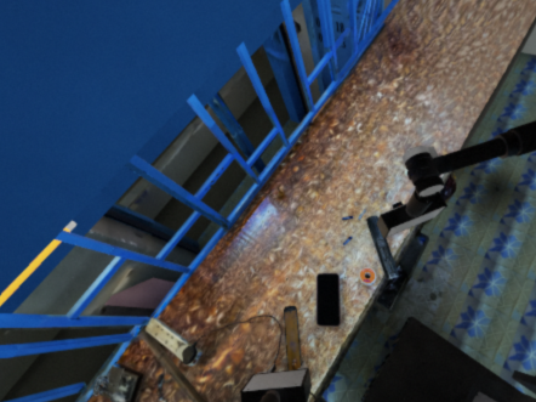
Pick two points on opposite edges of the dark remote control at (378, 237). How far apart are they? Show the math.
True size ≈ 22.3 cm
Edge pixels: (371, 216), (393, 277)
Apparent size = √((393 − 371)² + (277 − 216)²) = 65 px
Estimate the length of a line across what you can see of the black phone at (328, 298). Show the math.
True size ≈ 16.4 cm
Edge pixels: (328, 273), (328, 326)
Apparent size = 326 − 273 = 53 px
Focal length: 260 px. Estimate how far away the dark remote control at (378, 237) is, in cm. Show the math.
Distance = focal length × true size ÷ apparent size = 260 × 22.3 ÷ 65 = 89.2 cm
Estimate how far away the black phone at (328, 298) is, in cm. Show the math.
Distance = focal length × true size ÷ apparent size = 260 × 16.4 ÷ 53 = 80.5 cm
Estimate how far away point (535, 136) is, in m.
0.461
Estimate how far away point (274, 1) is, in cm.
70.2
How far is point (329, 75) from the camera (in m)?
1.954
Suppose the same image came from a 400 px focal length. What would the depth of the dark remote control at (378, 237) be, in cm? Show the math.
Distance = focal length × true size ÷ apparent size = 400 × 22.3 ÷ 65 = 137.2 cm
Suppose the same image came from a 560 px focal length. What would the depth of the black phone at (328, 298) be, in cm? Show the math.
Distance = focal length × true size ÷ apparent size = 560 × 16.4 ÷ 53 = 173.3 cm
